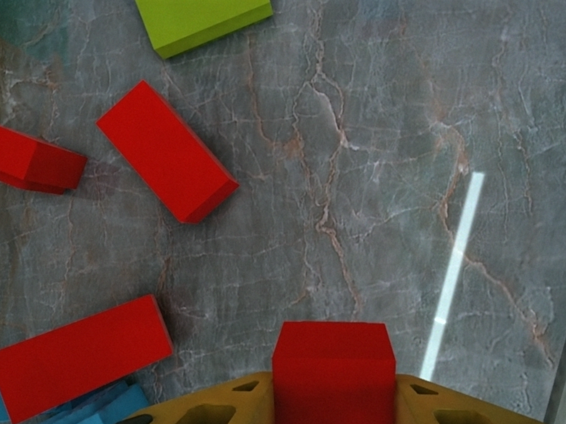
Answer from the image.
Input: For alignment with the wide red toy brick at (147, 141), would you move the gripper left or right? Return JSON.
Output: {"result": "left"}
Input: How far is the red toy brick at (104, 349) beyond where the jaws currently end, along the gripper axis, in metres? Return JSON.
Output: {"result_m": 0.036}
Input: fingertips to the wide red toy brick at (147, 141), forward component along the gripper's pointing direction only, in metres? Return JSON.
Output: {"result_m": 0.077}
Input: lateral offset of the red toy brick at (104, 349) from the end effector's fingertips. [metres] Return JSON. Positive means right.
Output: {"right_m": -0.106}
